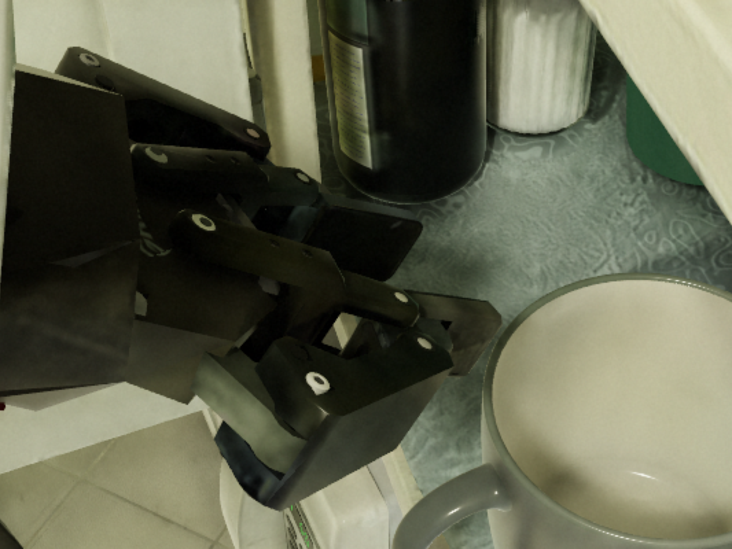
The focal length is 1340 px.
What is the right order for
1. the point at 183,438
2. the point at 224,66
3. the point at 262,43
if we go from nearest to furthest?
the point at 224,66
the point at 262,43
the point at 183,438

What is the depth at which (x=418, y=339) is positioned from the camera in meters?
0.307

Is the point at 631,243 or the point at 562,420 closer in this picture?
the point at 562,420

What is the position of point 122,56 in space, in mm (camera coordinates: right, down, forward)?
(-74, -66, 408)

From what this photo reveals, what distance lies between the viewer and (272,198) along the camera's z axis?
338mm

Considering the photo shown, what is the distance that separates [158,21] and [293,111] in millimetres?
84

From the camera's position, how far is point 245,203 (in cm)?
33.1

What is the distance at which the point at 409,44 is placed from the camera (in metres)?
0.512

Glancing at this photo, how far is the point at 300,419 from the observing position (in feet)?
0.862

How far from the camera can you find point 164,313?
0.878 ft

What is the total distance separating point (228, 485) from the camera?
70.9 centimetres

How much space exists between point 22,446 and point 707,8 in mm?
395

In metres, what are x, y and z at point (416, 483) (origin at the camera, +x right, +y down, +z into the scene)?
(0.018, 0.075, 0.484)

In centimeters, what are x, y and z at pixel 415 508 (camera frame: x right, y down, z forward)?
(1.4, 6.7, 38.4)

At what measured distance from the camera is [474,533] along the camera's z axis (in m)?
0.469

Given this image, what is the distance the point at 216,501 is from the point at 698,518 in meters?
0.503

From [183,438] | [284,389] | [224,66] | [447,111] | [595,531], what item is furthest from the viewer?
[183,438]

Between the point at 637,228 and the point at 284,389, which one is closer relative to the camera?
the point at 284,389

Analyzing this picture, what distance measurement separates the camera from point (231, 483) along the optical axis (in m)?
0.704

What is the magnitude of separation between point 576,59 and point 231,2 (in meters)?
0.216

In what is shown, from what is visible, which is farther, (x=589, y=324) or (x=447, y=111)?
(x=447, y=111)

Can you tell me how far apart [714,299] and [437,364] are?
0.145m

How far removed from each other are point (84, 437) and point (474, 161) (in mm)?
198
